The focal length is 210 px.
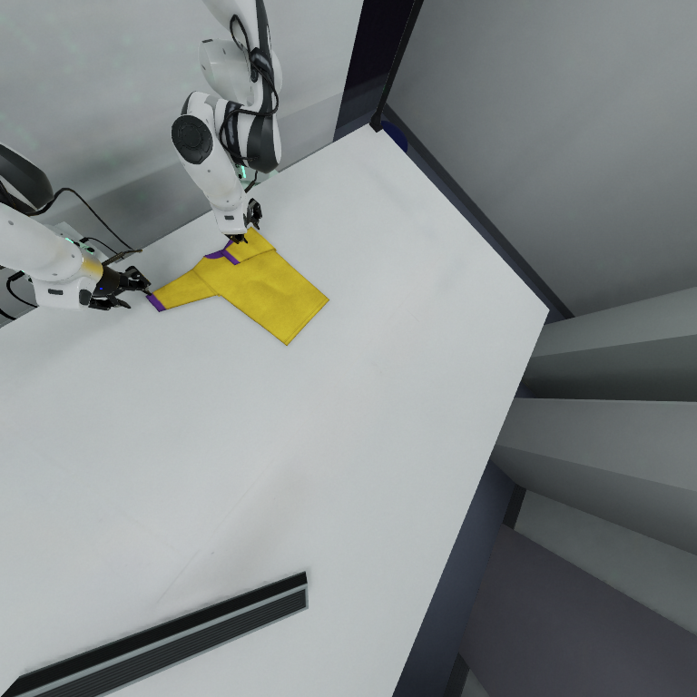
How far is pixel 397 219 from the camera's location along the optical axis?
1085 mm

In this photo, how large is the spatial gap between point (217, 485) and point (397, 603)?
74.4cm

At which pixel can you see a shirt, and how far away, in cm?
[285, 315], 79.5 cm

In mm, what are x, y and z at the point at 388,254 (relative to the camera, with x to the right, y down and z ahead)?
(198, -460, 1021)

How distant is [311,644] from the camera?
62.9cm

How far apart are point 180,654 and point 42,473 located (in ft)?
1.840

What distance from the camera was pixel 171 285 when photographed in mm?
693

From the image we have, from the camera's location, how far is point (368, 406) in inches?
32.88

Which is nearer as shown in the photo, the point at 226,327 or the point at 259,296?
the point at 226,327

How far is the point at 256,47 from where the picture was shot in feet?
1.257

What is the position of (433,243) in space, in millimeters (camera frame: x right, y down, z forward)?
(462, -571, 1135)

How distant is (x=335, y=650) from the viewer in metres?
0.645

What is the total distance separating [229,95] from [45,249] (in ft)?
2.523

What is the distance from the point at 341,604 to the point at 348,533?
19.6cm

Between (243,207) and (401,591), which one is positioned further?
(401,591)

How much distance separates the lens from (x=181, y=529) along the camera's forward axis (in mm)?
587

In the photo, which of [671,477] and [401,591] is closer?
[401,591]

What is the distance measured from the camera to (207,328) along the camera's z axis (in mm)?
707
